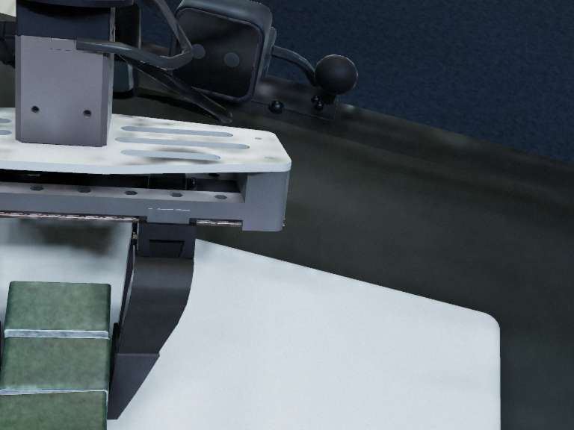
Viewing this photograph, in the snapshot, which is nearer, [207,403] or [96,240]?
[207,403]

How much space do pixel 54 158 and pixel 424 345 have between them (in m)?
0.189

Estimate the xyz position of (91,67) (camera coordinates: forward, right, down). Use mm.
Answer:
(260, -61, -46)

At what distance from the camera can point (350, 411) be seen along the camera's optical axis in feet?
1.116

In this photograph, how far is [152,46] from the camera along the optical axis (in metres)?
0.459

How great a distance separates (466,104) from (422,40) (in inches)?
7.47

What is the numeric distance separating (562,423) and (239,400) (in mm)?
145

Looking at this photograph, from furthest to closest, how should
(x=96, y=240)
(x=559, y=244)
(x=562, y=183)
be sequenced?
(x=562, y=183) → (x=559, y=244) → (x=96, y=240)

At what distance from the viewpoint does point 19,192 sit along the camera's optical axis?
264 mm

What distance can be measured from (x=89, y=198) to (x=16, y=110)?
0.036m

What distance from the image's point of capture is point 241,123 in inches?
17.29

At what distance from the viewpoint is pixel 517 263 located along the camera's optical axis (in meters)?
0.418

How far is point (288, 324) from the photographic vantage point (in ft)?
1.180

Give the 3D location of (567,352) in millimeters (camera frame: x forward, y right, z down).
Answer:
(391, 132, 65)

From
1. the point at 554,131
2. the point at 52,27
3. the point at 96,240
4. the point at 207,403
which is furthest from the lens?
the point at 554,131

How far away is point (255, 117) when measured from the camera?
0.444 meters

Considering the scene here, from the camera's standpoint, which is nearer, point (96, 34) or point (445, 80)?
point (96, 34)

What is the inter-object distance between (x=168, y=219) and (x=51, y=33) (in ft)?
0.227

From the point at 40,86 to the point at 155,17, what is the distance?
141.3cm

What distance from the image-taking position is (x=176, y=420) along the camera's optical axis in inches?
12.71

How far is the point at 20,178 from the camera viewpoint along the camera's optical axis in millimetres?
287

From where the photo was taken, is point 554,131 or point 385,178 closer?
point 385,178

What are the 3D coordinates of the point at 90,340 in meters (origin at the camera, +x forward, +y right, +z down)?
(0.295, -0.069, 0.044)
